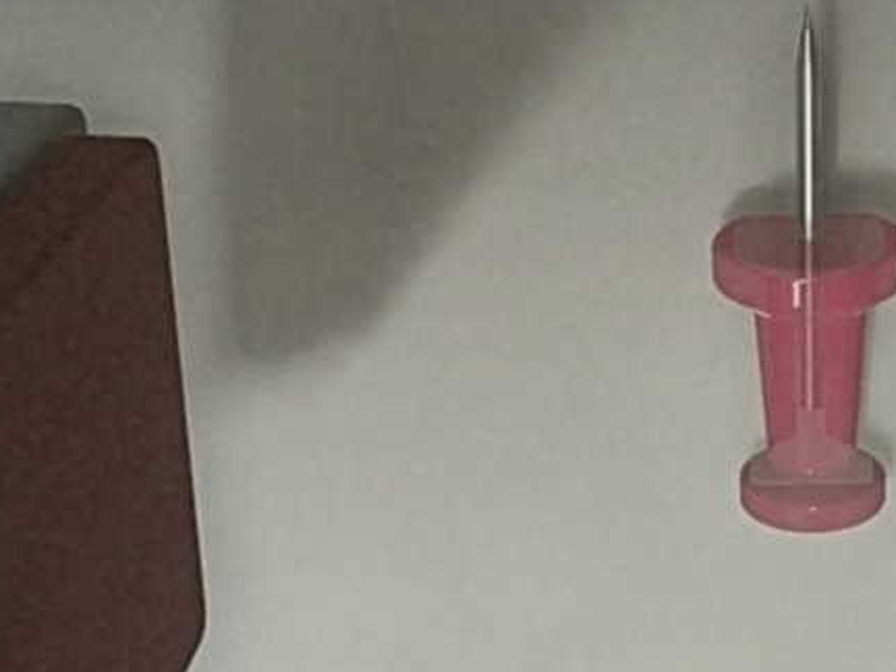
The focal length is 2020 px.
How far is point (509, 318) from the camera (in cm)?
9.4
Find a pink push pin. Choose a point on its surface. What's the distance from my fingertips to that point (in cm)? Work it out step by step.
Where the fingertips would meet: pixel (773, 418), depth ≈ 7.8 cm
Pink push pin: pixel (793, 258), depth ≈ 8.7 cm
Forward = object depth − fingertip depth = 8.7 − 7.8 = 0.9 cm
Right of the fingertips ≈ 0.1 cm
Down from the fingertips ≈ -0.7 cm
Total distance = √(forward² + right² + down²) = √(0.9² + 0.1² + (-0.7)²) = 1.1 cm
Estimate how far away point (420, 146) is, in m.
0.09
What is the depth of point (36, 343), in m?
0.06
